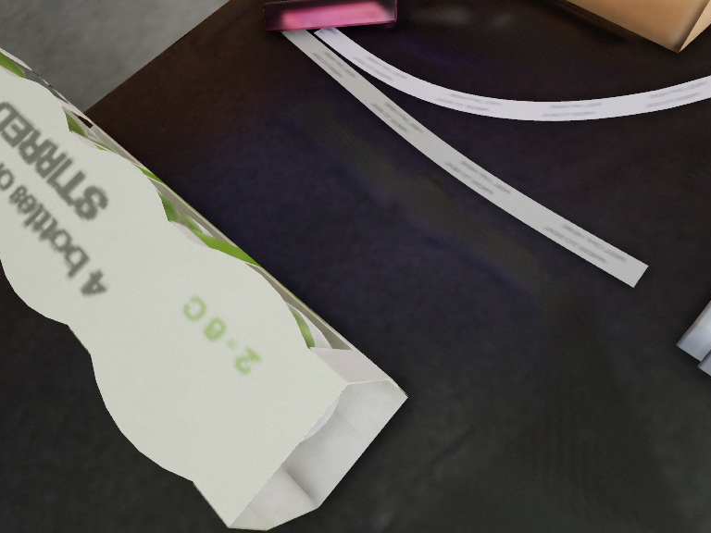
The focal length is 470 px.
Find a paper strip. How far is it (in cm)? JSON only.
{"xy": [620, 262], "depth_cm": 21.7}
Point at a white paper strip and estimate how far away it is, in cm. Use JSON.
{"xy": [686, 90], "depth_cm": 24.8}
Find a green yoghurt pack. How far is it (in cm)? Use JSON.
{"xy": [210, 352], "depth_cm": 12.8}
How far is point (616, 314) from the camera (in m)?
0.210
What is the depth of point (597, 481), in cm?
18.6
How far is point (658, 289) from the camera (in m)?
0.211
